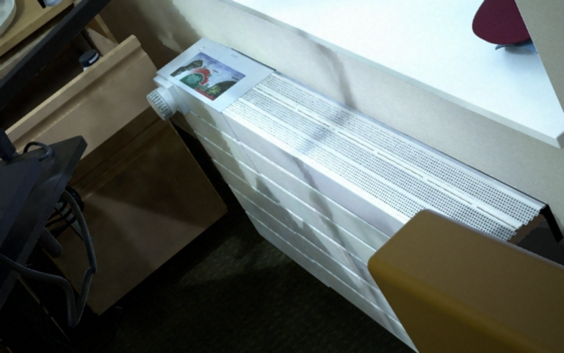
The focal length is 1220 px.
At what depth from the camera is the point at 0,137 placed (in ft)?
6.584

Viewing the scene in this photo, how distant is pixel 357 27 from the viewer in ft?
5.591

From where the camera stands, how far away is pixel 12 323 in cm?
210.5

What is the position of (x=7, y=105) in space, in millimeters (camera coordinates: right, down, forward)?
(-611, -158, 2708)

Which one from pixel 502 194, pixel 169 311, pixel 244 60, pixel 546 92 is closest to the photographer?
pixel 546 92

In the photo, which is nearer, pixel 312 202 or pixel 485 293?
pixel 485 293

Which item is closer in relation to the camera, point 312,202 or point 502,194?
point 502,194

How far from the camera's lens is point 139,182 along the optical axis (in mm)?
2712

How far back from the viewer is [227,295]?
2.723 meters

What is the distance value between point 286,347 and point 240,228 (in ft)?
1.606

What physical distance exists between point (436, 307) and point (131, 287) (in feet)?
5.114

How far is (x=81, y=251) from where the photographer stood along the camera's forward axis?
2.697 m

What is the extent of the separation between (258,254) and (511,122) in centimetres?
147.9

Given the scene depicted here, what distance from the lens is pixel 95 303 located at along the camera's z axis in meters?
2.754

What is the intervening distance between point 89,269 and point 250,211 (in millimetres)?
673

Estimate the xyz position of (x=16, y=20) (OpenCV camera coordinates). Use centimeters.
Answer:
(-55.9, -32.7, 255.9)

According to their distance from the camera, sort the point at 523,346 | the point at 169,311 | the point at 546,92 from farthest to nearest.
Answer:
1. the point at 169,311
2. the point at 546,92
3. the point at 523,346

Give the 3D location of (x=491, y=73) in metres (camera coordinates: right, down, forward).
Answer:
(0.250, -0.122, 1.449)

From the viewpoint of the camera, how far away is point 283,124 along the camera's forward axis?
1.946 m

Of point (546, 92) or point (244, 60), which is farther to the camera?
point (244, 60)

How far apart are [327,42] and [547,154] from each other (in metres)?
0.437

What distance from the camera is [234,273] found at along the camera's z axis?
9.097 feet

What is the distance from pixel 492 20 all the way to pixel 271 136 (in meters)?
0.586
